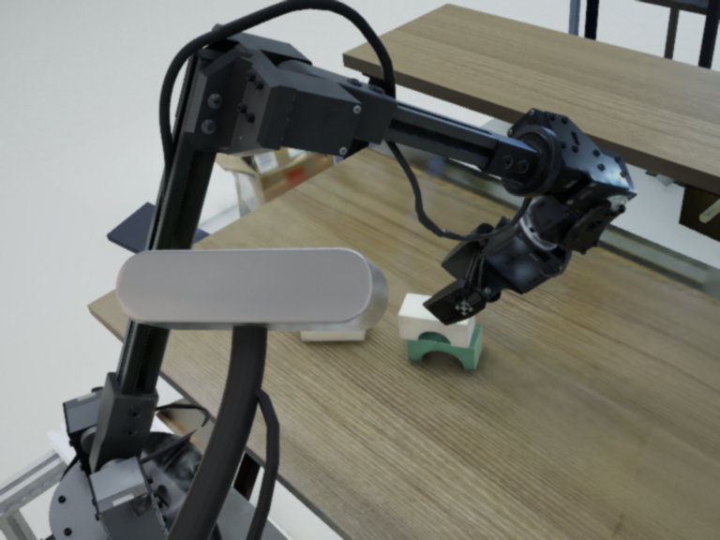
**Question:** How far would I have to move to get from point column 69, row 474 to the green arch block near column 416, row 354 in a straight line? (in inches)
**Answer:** 12.1

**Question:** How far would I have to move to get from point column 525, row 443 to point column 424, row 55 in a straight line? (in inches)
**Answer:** 18.7

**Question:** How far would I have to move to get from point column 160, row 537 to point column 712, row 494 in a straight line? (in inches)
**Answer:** 15.4

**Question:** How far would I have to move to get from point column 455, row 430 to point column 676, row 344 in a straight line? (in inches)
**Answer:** 8.5

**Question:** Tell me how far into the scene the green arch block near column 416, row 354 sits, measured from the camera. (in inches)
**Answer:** 28.1

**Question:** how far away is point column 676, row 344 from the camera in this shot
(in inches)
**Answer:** 27.7

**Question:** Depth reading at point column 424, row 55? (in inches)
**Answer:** 35.9

